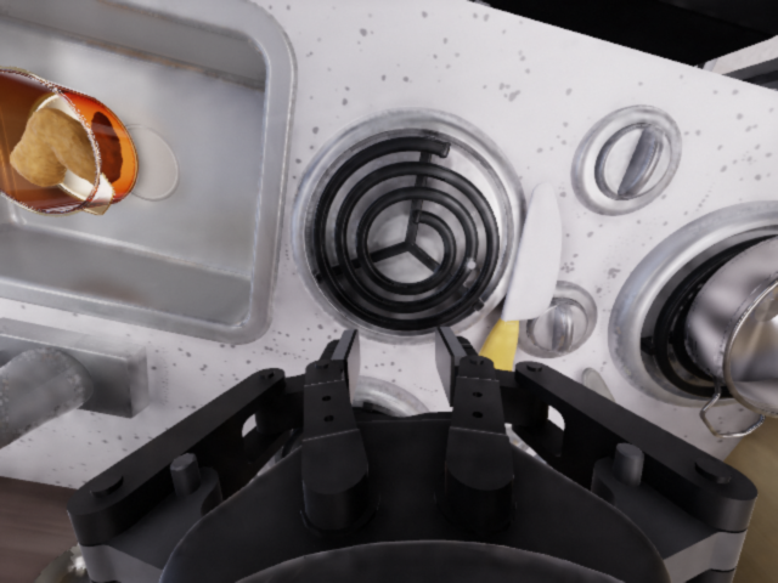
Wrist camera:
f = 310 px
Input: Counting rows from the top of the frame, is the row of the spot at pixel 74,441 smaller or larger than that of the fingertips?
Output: The row number is larger for the spot at pixel 74,441.
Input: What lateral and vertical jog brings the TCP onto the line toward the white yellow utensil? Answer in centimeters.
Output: Go 7.4 cm right and 3.3 cm up.
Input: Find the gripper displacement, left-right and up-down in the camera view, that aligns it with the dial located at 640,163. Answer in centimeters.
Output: Shift it 11.6 cm right and 9.0 cm up.
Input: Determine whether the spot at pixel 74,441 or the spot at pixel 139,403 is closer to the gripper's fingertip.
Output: The spot at pixel 139,403, it's closer.
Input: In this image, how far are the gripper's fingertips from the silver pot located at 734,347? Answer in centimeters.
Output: The gap is 19.5 cm.
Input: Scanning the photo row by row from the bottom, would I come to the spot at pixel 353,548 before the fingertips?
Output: Yes.
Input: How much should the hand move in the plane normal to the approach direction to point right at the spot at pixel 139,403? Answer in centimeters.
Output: You'd move 18.0 cm left and 6.3 cm down.
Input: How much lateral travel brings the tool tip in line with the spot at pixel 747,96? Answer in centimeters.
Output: It comes to 17.3 cm right.
